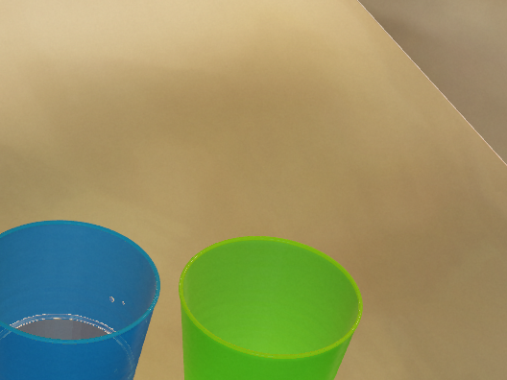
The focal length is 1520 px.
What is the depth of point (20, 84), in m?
0.85
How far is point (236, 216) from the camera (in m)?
0.79
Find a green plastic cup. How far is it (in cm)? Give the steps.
Pixel: (277, 355)
Opposite edges: (183, 359), (346, 349)
Apparent size = √((346 − 183)² + (359 − 349)²) = 163 px
Real size ≈ 6.7 cm
Distance = focal length × real size / apparent size = 1520 × 6.7 / 163 = 62.5 cm
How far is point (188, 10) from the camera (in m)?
0.94
